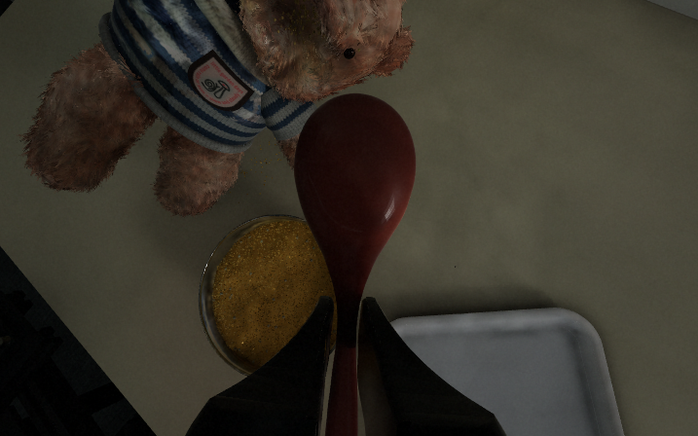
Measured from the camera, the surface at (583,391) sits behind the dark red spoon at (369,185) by 17 cm.
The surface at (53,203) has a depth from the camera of 38 cm.
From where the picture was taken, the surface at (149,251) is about 35 cm away.
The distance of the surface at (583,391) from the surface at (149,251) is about 48 cm.
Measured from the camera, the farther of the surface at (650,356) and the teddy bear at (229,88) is the surface at (650,356).
